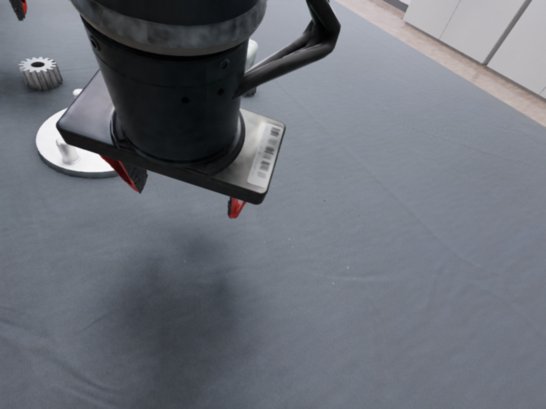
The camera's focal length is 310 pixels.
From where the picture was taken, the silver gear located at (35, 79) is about 15.7 inches away.
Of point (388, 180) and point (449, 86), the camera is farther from point (449, 86).
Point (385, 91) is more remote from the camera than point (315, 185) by 7.9 inches.
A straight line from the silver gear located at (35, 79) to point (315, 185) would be 15.3 inches long.
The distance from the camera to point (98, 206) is 12.0 inches.
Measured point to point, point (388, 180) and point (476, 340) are 8.1 inches apart.
